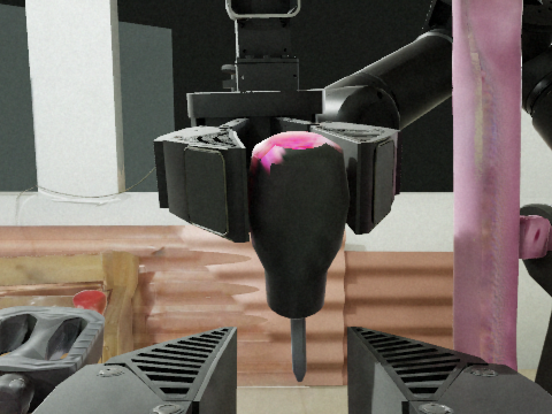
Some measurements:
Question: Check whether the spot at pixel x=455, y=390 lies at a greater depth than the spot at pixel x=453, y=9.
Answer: no

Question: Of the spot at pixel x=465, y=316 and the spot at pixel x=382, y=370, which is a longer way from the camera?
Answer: the spot at pixel x=465, y=316

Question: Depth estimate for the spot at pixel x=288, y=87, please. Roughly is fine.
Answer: about 0.31 meters

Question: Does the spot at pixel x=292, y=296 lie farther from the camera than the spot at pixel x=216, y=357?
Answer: yes

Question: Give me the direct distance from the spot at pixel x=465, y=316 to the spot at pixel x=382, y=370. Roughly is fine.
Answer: about 0.12 meters

